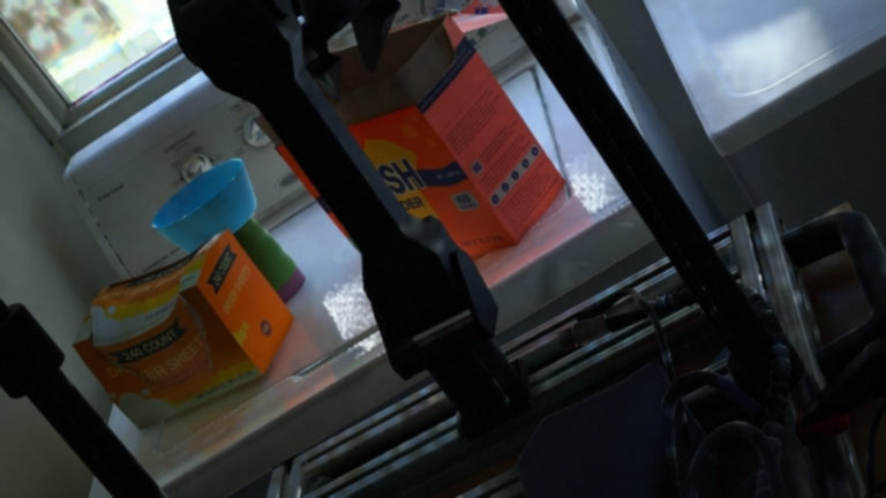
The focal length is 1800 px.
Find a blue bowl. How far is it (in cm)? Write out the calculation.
Location: (199, 218)
Edges: (166, 237), (250, 181)
Size in pixels = √((250 − 166)² + (237 − 181)²) = 101 px
Real size ≈ 11.0 cm
Depth = focal length × real size ÷ size in pixels = 1800 × 11.0 ÷ 101 = 196.0 cm
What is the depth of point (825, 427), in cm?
114.9
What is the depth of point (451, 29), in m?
1.737
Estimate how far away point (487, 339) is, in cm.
141.9
